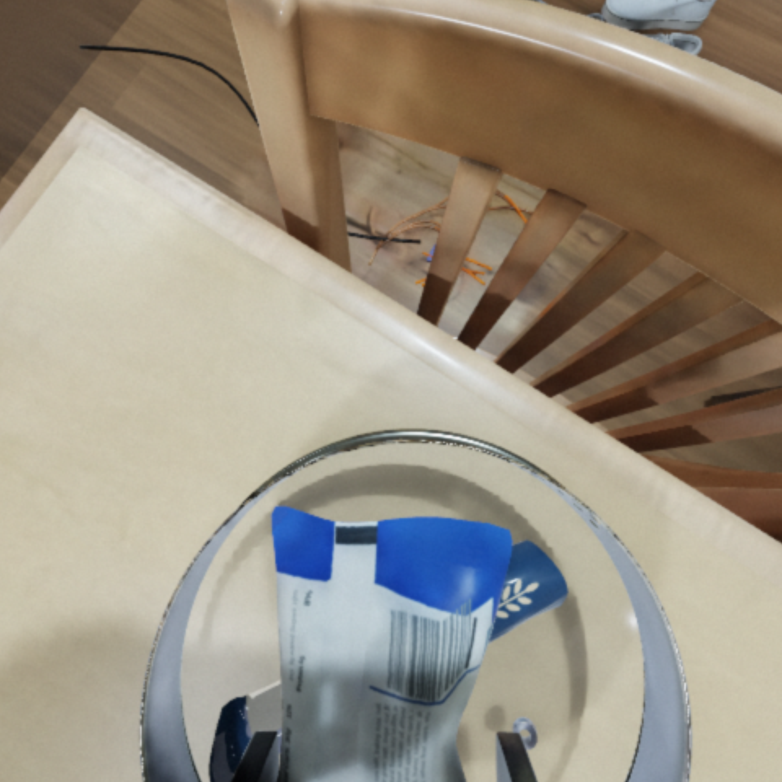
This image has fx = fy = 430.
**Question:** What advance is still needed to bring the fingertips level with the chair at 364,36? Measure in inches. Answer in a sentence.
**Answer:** The remaining forward travel before the fingers are even with the chair at 364,36 is 0.5 in.

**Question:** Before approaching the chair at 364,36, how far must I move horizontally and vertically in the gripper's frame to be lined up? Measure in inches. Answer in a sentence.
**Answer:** The sideways and vertical offset from the gripper's axis to the chair at 364,36 is 0.4 in to the left and 10.4 in up.

